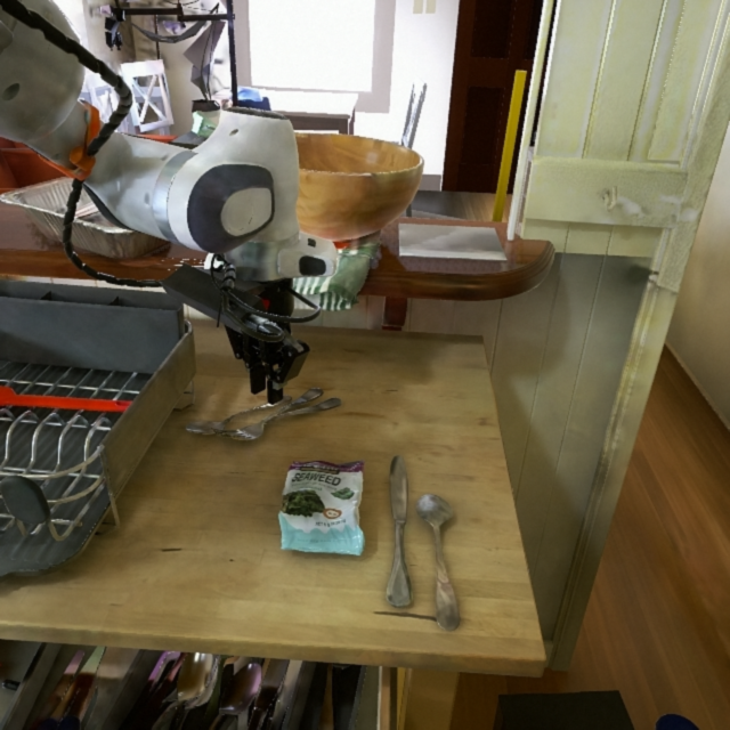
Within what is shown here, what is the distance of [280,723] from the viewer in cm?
74.3

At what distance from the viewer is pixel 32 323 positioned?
90.1 cm

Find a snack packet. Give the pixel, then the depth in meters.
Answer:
(322, 505), 0.724 meters

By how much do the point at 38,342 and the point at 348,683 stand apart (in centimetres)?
59.6

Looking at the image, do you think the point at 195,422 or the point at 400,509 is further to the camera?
the point at 195,422

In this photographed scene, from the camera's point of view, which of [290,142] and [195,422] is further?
[195,422]

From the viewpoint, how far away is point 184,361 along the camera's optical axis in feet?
2.858

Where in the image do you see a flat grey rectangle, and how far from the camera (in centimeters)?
[459,243], 111.2 centimeters

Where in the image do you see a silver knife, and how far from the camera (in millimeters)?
(399, 499), 796 millimeters

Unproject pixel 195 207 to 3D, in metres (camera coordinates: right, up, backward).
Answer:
(-0.158, 0.147, -0.633)

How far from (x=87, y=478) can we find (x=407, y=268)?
52.9cm

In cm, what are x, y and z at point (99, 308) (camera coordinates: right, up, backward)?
(-34.1, 7.3, -87.5)

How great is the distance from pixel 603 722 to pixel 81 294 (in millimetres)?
1132

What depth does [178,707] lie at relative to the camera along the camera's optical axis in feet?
2.399

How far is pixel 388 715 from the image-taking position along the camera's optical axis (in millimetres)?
661

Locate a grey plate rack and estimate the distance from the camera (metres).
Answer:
(31,503), 0.604 metres

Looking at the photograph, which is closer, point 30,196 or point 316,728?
point 316,728

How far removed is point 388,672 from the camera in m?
0.702

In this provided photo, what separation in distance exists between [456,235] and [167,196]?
2.003 feet

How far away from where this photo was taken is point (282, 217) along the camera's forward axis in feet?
2.423

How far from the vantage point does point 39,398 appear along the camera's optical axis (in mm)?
845
